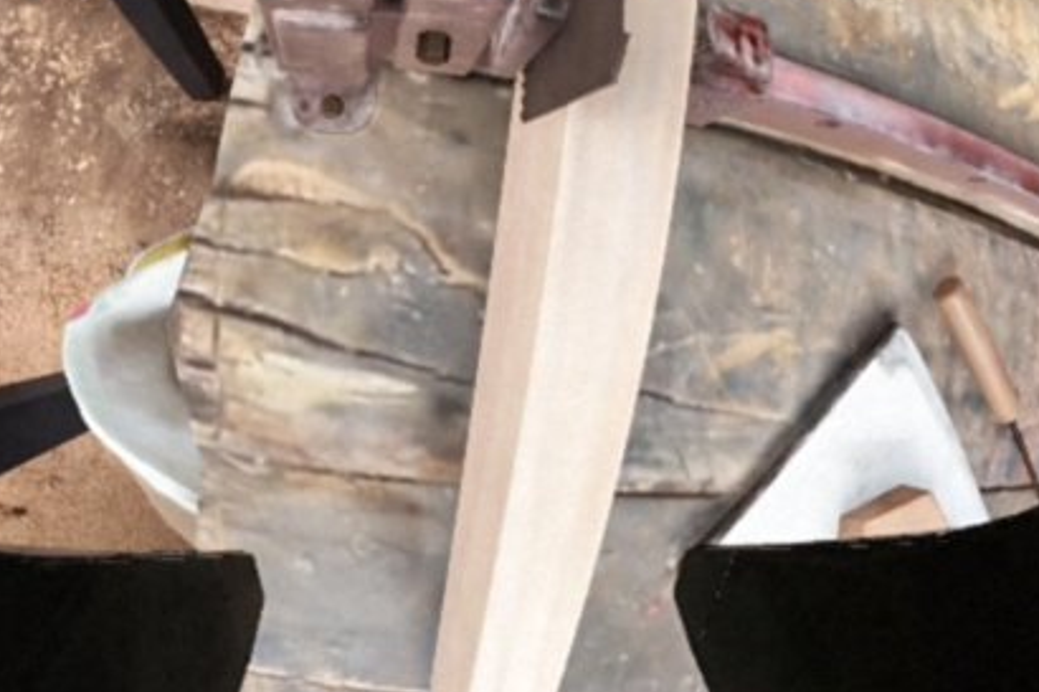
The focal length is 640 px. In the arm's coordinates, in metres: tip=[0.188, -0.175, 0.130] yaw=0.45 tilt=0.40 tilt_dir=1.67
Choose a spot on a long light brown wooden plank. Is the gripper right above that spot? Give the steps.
Long light brown wooden plank: pixel (558, 269)
Spot straight below the gripper: (401, 405)
Offset right in the picture ≈ 0.028 m
Offset up in the picture ≈ 0.046 m
Picture right, in the arm's axes = (cos(yaw), sin(yaw)) = (cos(0.45), sin(0.45)) = (0.900, 0.435)
Picture up, in the arm's axes = (-sin(yaw), cos(yaw)) = (-0.435, 0.900)
Move = offset right × picture right + offset up × picture up = 0.028 × (0.900, 0.435) + 0.046 × (-0.435, 0.900) = (0.005, 0.054) m
Target = tip + move = (0.188, -0.175) + (0.005, 0.054) = (0.193, -0.121) m
Distance to move = √(0.005² + 0.054²) = 0.054 m
Lined up (within 0.02 m)? 0.054 ≥ 0.02, so no
